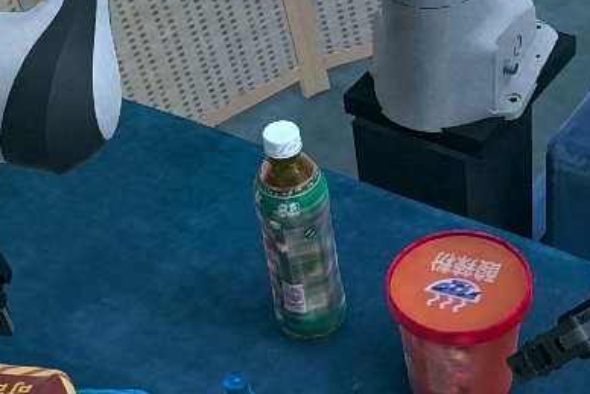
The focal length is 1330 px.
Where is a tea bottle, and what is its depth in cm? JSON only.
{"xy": [294, 254], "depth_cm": 111.6}
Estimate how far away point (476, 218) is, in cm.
142.4
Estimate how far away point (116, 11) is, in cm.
235.7
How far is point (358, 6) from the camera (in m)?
2.68
